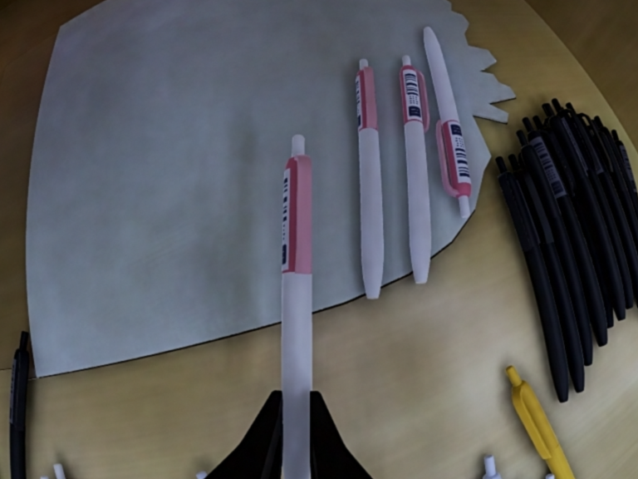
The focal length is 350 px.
In this picture, how far from the camera is the yellow pen at (529,417) (m)?
Answer: 0.138 m
What's the length of the vector from the black pen at (20,354) to pixel (365,256) (m)?
Answer: 0.194 m
Report the depth value at pixel (619,177). Give it in m.
Answer: 0.174 m
How far from the camera would you say the black pen at (20,354) is (m)?
Answer: 0.138 m
depth check: pixel (117,86) vs pixel (257,258), which is farther
Answer: pixel (117,86)
